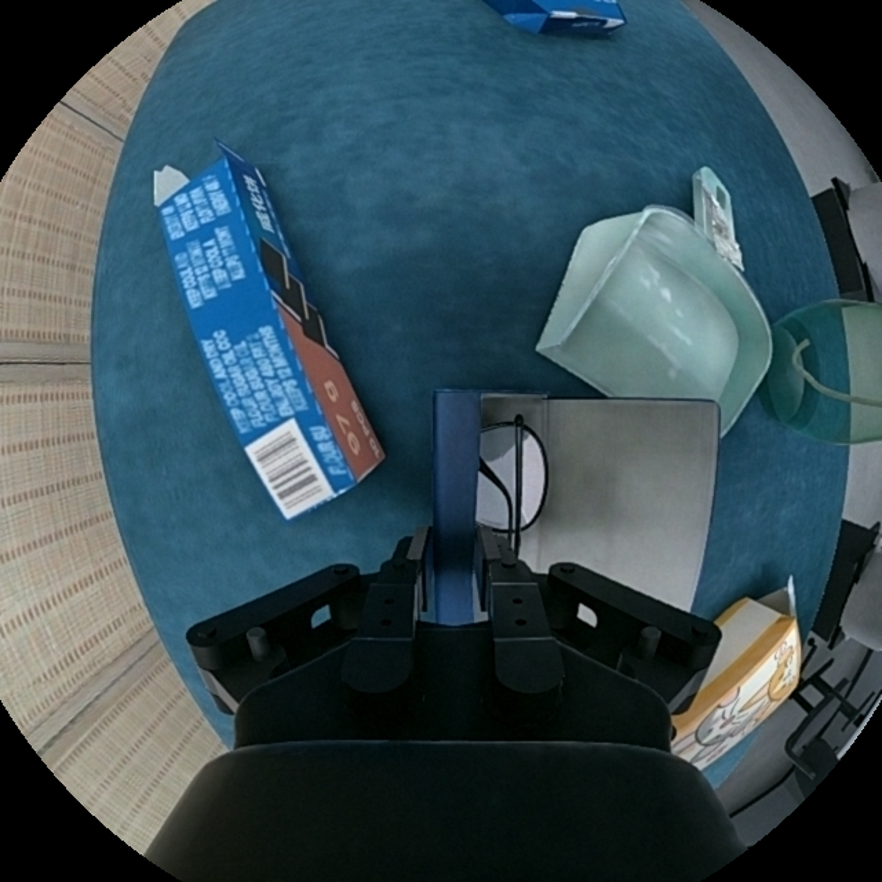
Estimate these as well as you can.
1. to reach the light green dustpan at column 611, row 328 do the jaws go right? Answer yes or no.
Yes
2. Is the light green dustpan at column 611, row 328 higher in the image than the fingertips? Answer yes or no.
Yes
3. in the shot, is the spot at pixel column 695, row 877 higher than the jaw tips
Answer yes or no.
No
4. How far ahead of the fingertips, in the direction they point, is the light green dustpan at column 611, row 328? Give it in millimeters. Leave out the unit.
55
